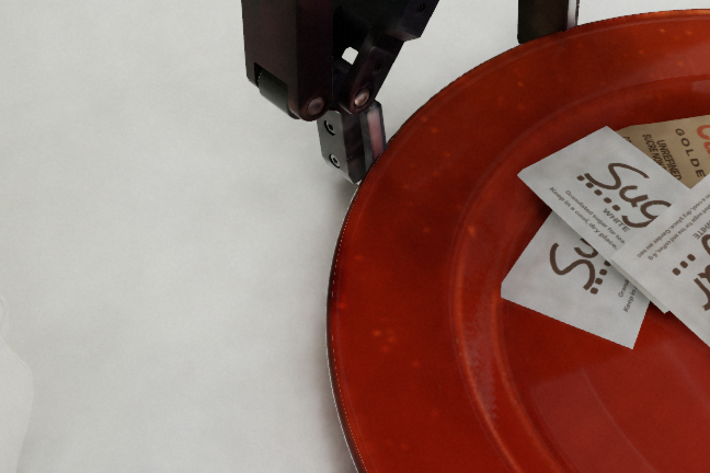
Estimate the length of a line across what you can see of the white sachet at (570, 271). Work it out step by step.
Actual size ≈ 4.0 cm
Endpoints: (522, 252), (649, 302)
Apparent size = √((649 - 522)² + (302 - 252)²) = 136 px
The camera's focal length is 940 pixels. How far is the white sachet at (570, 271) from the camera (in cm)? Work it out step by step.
Distance = focal length · actual size / apparent size = 940 · 4.0 / 136 = 27.6 cm
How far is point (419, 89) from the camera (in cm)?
35.0
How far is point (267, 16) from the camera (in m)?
0.25
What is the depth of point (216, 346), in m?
0.27
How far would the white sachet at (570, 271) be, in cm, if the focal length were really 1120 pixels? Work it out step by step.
Distance = focal length · actual size / apparent size = 1120 · 4.0 / 136 = 32.9 cm
